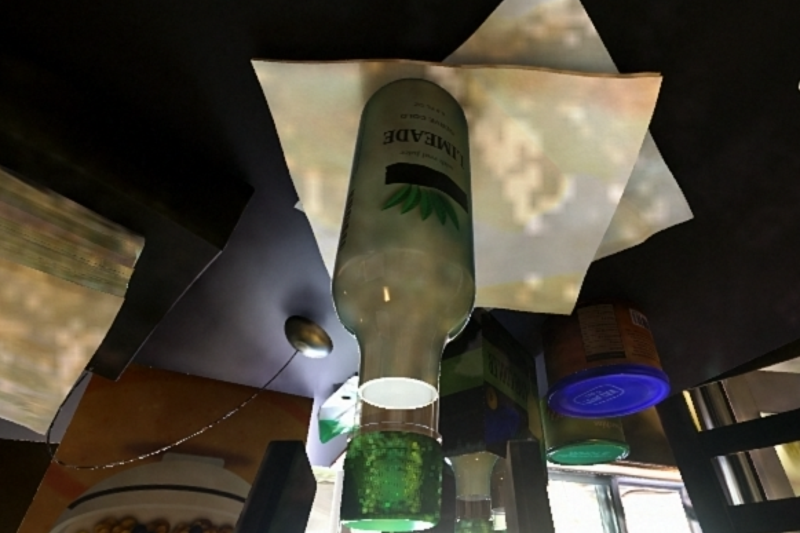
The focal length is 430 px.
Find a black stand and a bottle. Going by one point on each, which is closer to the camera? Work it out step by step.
Black stand: at (152, 193), depth ≈ 19.3 cm
Bottle: at (402, 170), depth ≈ 14.1 cm
Depths: 14.1 < 19.3
Closer: bottle
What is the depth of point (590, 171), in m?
0.201
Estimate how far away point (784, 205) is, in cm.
24.9
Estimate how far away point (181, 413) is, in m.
0.402
